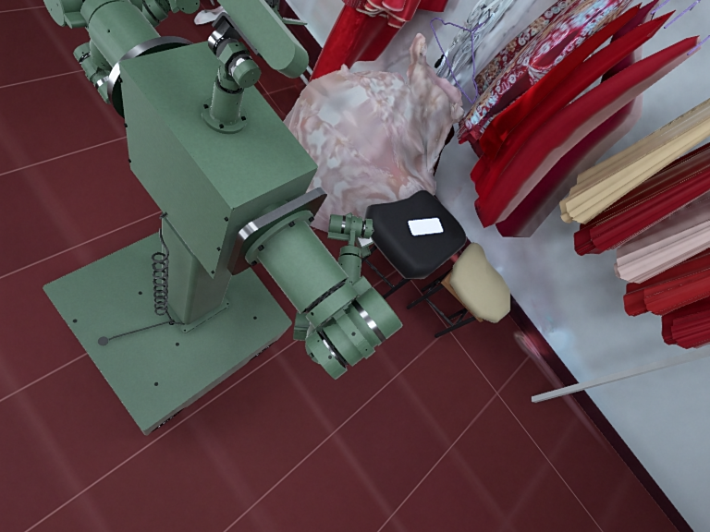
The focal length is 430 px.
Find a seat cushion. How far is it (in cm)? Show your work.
Pixel: (488, 299)
Opposite edges: (460, 256), (501, 318)
Size in pixels = √((501 - 460)² + (318 - 256)²) = 74 px
True size ≈ 31.2 cm
Depth = focal length · true size / size in pixels = 430 · 31.2 / 74 = 181.3 cm
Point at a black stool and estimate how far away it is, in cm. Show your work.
Pixel: (428, 250)
Opposite edges: (386, 203), (429, 274)
Size in pixels = √((429 - 386)² + (274 - 203)²) = 83 px
True size ≈ 34.3 cm
Depth = focal length · true size / size in pixels = 430 · 34.3 / 83 = 177.7 cm
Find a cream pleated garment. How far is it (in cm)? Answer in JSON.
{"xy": [642, 161], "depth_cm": 121.2}
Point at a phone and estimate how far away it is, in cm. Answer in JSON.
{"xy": [429, 225], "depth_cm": 179.4}
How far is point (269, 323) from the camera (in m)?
1.520
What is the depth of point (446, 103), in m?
1.670
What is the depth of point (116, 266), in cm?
140.1
